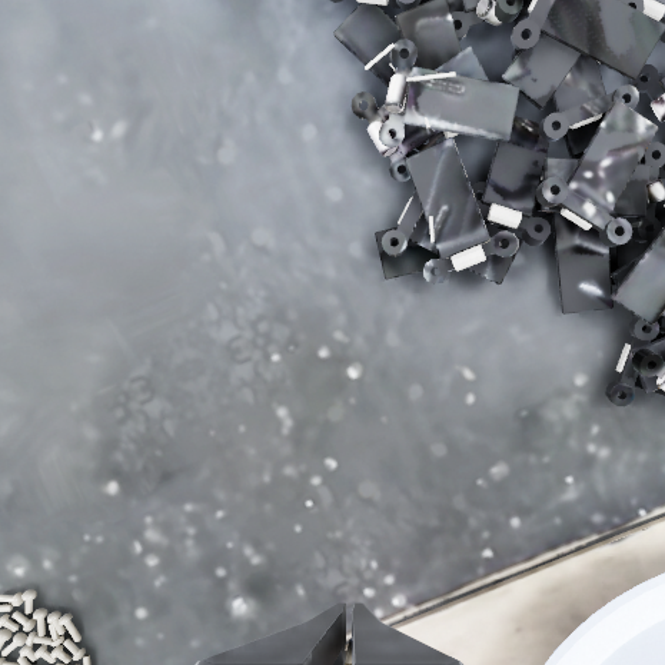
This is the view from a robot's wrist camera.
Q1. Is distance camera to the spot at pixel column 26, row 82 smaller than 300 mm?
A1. Yes

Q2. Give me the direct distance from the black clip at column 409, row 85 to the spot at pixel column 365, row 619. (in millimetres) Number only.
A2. 153

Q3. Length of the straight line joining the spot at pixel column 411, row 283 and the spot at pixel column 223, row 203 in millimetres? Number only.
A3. 72

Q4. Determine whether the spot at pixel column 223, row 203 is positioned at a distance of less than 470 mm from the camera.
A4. Yes

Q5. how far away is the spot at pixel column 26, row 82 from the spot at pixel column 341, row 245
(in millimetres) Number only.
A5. 123

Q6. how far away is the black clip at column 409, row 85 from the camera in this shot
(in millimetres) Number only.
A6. 173

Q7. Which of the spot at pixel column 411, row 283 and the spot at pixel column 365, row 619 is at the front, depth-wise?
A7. spot at pixel column 365, row 619

